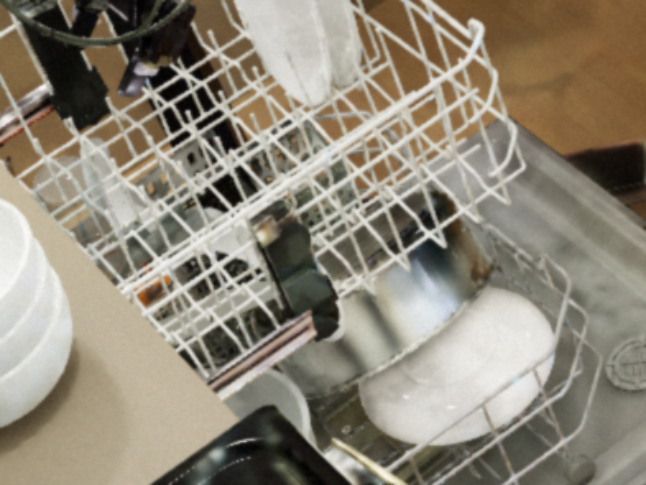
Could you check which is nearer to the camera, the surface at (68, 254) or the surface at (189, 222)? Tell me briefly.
The surface at (68, 254) is nearer.
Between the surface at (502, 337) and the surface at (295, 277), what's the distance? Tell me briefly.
The distance is about 0.37 m.
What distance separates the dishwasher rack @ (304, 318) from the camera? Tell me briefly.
Estimated at 2.56 m.
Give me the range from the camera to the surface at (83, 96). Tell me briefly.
About 2.94 m from the camera.
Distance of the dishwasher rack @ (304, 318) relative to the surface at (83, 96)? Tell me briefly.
They're about 0.50 m apart.
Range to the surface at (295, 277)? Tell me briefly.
About 2.54 m from the camera.
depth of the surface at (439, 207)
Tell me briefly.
Approximately 2.91 m.
